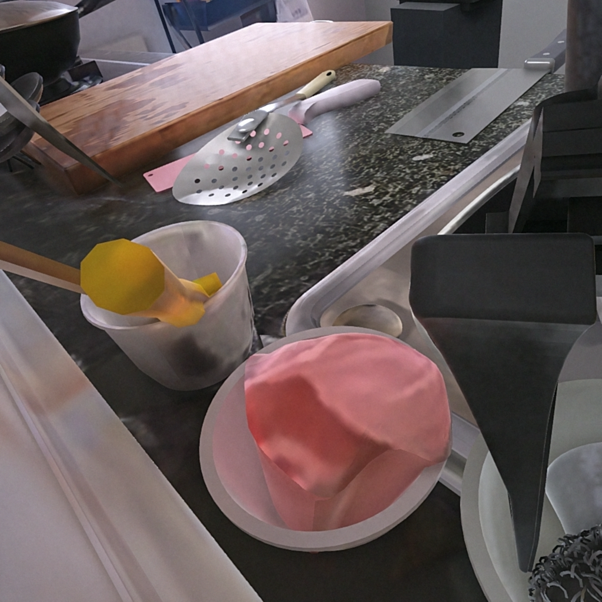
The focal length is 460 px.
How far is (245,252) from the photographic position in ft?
0.729

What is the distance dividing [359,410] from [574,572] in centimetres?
6.7

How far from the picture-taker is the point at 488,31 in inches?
32.71

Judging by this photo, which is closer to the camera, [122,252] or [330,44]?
[122,252]

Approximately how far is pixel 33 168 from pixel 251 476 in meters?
0.564

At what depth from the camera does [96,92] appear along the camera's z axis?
2.294 feet

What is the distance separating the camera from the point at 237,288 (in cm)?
21.9

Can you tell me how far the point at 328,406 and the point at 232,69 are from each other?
0.612m

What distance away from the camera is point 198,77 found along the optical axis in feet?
2.090

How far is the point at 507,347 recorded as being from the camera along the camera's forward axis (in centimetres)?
6.8

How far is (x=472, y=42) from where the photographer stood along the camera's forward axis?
0.825 metres

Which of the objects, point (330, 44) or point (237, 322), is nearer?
point (237, 322)

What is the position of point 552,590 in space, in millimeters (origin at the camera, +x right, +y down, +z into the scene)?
(66, 76, 119)

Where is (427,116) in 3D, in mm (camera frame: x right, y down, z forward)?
(124, -181, 445)

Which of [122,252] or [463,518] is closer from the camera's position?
[122,252]

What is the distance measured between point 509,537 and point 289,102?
1.434ft

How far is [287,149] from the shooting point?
40.7 cm
